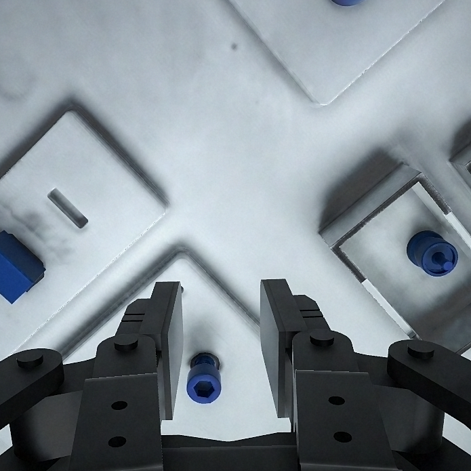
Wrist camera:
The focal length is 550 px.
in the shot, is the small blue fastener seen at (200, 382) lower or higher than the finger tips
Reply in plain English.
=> The small blue fastener seen at (200, 382) is lower in the shot.
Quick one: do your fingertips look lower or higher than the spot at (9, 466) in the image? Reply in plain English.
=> In the image, the fingertips appear higher than the spot at (9, 466).
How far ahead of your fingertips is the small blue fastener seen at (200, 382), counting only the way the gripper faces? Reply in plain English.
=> For the fingertips to be even with the small blue fastener seen at (200, 382), the arm must advance 41 mm.
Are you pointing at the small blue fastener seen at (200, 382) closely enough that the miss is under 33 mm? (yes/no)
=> No.
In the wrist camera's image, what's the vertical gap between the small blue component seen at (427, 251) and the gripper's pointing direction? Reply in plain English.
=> The up/down offset of the small blue component seen at (427, 251) from the tool axis, in the tool frame, is 5 mm up.
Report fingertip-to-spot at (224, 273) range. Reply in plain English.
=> The straight-line distance between the gripper tips and the spot at (224, 273) is 64 mm.
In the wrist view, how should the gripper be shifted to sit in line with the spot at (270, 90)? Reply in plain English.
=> In the plane at right angles to the fingers, the tool must move to align with the spot at (270, 90) by 18 mm right and 61 mm up.
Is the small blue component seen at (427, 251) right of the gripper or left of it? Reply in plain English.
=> To line up with the small blue component seen at (427, 251), the gripper must shift right.
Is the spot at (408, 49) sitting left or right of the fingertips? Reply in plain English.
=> Aligning the TCP with the spot at (408, 49) requires a shift to the right.
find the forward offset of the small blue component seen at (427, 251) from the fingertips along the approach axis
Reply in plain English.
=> The along-axis distance from the fingertips to the small blue component seen at (427, 251) works out to 49 mm.
